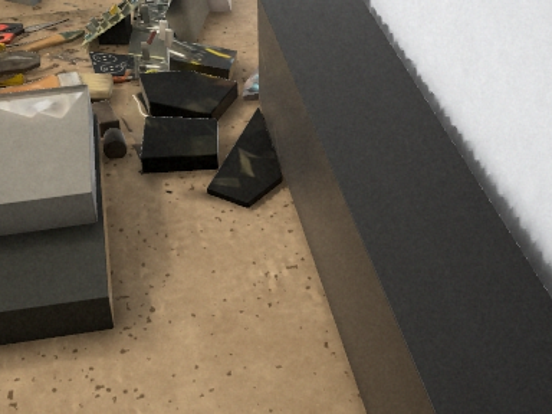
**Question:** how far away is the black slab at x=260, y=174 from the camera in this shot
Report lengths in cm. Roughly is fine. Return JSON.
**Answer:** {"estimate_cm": 94}

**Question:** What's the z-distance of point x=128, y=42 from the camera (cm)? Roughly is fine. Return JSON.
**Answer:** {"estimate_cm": 118}

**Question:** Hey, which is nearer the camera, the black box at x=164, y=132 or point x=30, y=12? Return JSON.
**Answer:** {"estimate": "black box at x=164, y=132"}

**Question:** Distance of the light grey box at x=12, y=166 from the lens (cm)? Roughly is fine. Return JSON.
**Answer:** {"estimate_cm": 83}

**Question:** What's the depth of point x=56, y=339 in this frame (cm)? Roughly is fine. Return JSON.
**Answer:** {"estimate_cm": 76}

